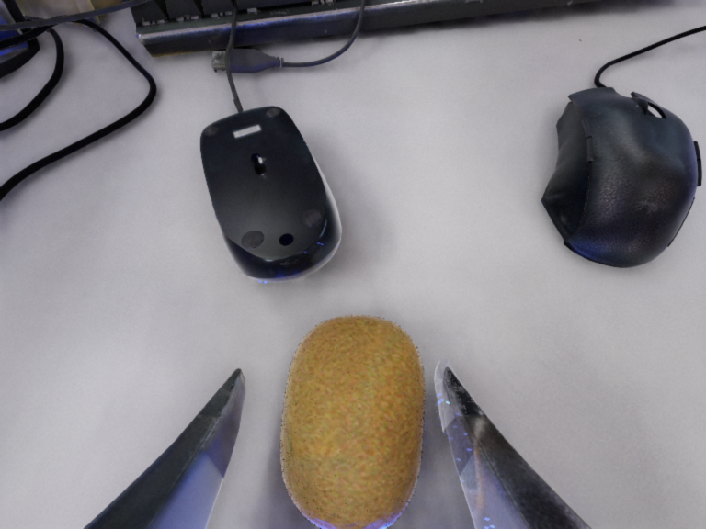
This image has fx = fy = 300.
* **the black cable located at [153, 84] ↔ point [455, 260] distance:** 23.3 centimetres
* **the black mouse located at [648, 169] observed depth:** 14.2 centimetres
* **point [255, 30] distance from lens:** 21.3 centimetres
* **camera-to-black cable located at [153, 84] distance:** 20.5 centimetres
* **Distance (the black mouse located at [648, 169], the brown kiwi located at [335, 443]):** 18.4 centimetres
* **point [299, 172] camera depth:** 13.9 centimetres
* **closer: the brown kiwi located at [335, 443] or point [571, 91]:** the brown kiwi located at [335, 443]
* **camera depth of point [224, 179]:** 14.0 centimetres
